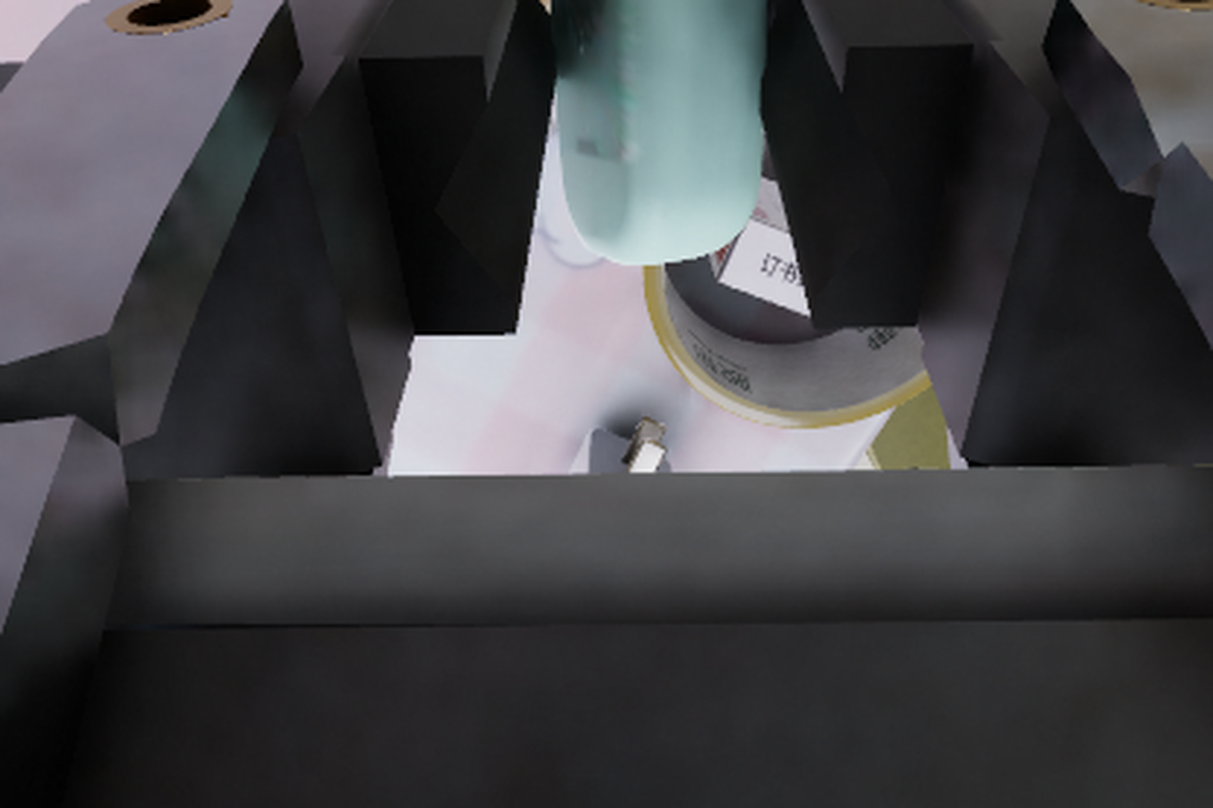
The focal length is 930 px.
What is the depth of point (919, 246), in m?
0.064
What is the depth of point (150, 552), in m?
0.026
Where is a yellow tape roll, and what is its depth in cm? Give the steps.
Pixel: (823, 398)
Edge pixels: (653, 328), (915, 395)
Size in pixels = sqrt((915 - 653)**2 + (395 - 328)**2) = 270 px
Physical size ~ 6.3 cm
Distance from the camera = focal length * physical size / size in pixels = 930 * 6.3 / 270 = 21.7 cm
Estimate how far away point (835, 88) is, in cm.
7.8
